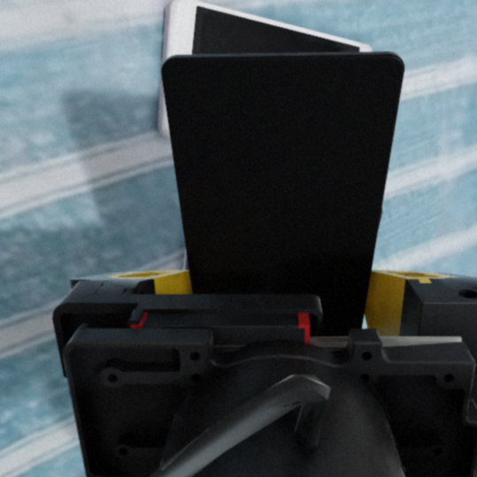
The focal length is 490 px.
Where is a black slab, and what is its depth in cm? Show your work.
Pixel: (262, 164)
Edge pixels: (178, 196), (383, 193)
Span in pixels = √((383 − 178)² + (196 − 193)²) = 205 px
True span ≈ 7.3 cm
Depth = focal length × true span ÷ span in pixels = 490 × 7.3 ÷ 205 = 17.4 cm
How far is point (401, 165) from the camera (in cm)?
40.7
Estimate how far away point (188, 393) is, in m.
0.119
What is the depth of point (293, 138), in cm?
16.2
